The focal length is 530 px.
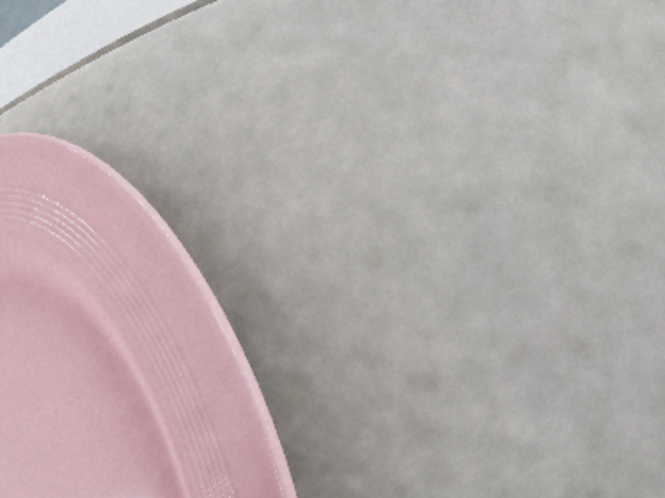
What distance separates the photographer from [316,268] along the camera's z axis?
94 millimetres

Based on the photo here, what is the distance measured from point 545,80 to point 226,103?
65 mm

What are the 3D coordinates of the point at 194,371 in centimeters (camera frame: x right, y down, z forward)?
(-2.1, 1.9, 7.7)

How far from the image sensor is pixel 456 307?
83 millimetres

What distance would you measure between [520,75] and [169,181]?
0.07 m

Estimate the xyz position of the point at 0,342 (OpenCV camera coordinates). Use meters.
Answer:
(-0.092, 0.025, 0.124)

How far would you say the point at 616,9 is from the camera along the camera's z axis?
79 millimetres

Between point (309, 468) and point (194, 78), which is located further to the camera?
point (194, 78)

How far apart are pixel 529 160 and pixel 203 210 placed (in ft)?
0.21

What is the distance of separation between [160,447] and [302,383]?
3.2 cm

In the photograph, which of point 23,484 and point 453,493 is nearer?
point 453,493

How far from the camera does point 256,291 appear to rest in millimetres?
99

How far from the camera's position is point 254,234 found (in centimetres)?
10.1

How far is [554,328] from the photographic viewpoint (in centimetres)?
7.7

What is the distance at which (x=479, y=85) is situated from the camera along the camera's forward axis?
0.09 metres

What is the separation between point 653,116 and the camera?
7.4 centimetres

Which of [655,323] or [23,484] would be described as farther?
[23,484]

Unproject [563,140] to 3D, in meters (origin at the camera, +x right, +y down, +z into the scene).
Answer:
(0.038, -0.018, 0.080)

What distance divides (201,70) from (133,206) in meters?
0.05

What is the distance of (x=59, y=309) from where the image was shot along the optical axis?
11.3 cm
